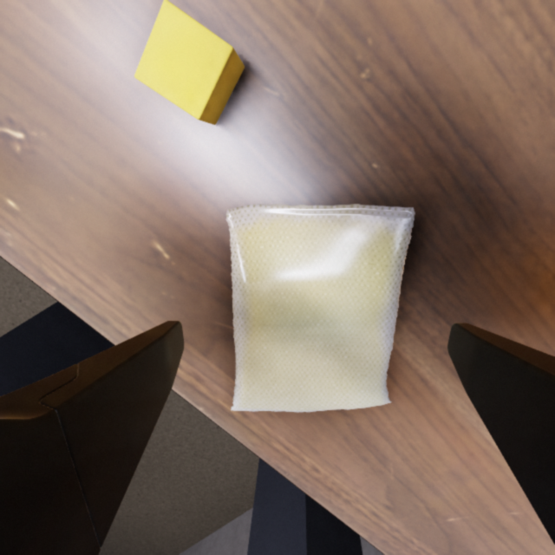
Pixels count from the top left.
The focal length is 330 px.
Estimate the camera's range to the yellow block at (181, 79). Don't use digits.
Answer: eleven centimetres
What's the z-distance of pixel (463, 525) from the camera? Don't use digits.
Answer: twenty-one centimetres
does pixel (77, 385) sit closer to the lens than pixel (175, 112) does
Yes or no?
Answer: yes
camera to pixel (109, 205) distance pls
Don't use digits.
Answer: fifteen centimetres
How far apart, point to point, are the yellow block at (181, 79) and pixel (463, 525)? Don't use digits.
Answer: twenty-nine centimetres
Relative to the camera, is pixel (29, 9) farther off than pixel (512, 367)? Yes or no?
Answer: yes
